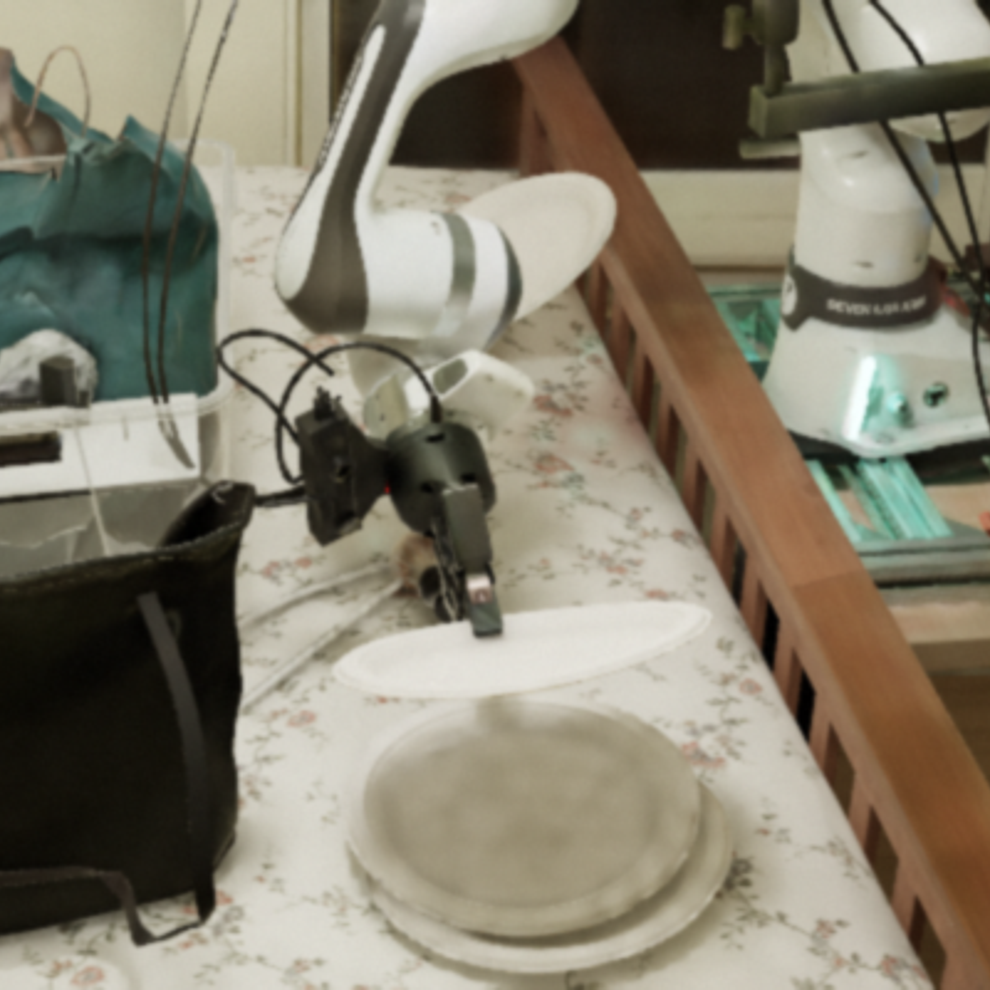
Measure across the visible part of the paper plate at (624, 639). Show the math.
True size ~ 24.2 cm
Opposite edges: (334, 677), (704, 630)
Apparent size = sqrt((704 - 334)**2 + (677 - 630)**2) = 373 px
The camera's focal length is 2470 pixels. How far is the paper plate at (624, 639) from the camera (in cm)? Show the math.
Depth = focal length * true size / apparent size = 2470 * 24.2 / 373 = 160.3 cm
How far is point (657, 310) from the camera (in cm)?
223.1
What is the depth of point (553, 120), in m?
2.611
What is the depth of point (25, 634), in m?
1.546
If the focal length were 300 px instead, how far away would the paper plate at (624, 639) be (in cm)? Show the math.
Depth = focal length * true size / apparent size = 300 * 24.2 / 373 = 19.5 cm
